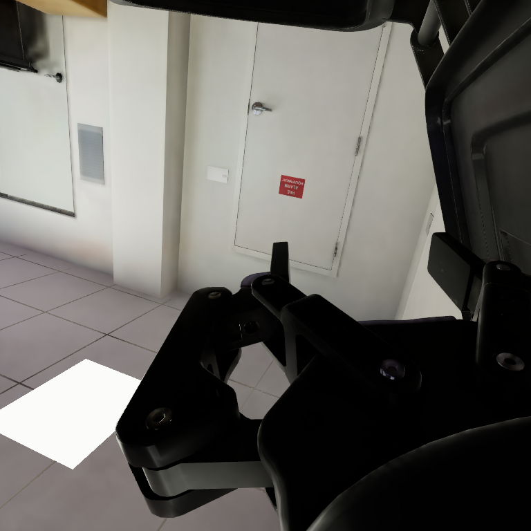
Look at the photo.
- how much left or right till im lined up with point column 418, row 57
Use centimetres. Just the number. Count right as positive.
= +14.7
- Do we move right or left to line up with point column 487, row 169?
= right
- What's the forward offset of point column 487, row 169 from the fingertips along the tool axis (centimetres)? Just the number.
= 26.5
- I need to center on point column 420, row 42. Shift left or right?
= right
- How far away along the pointing direction is point column 418, row 57 from the gripper fingertips (centimetres)? Just the number.
= 36.0
- To have my jaws aim straight at point column 418, row 57, which way in my camera view: up or down?
= up
- Give the depth of point column 420, row 42 relative to the camera. Use centimetres. Just the number.
= 43.0
